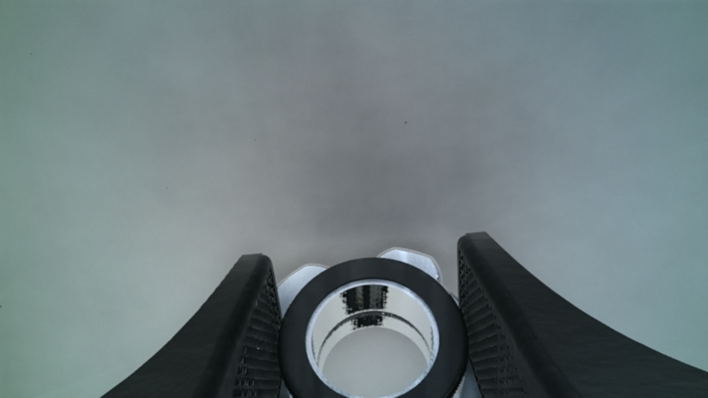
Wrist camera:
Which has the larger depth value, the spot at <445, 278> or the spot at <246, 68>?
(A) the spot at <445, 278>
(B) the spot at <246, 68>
A
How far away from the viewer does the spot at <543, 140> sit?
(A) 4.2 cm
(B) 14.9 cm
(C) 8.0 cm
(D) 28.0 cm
B
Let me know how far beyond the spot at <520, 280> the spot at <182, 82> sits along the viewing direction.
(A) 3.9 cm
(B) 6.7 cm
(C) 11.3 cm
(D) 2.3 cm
A
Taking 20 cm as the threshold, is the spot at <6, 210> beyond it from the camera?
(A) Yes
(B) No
B
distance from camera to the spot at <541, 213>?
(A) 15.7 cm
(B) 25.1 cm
A
